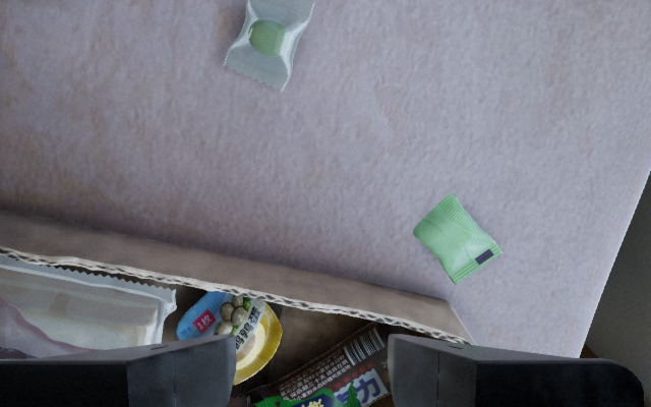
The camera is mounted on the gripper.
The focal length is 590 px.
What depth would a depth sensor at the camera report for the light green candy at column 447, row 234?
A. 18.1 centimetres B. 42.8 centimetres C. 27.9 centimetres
C
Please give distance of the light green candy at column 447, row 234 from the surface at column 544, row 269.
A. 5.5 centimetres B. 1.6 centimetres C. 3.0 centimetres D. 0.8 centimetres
A
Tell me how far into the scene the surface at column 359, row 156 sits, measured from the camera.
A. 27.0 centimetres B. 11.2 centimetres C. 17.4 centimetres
A
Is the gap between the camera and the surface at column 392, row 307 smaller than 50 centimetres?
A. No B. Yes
B
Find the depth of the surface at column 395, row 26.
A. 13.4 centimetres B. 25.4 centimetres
B
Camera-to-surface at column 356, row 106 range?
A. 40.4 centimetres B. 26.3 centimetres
B
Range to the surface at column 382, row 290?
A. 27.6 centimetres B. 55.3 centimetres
A
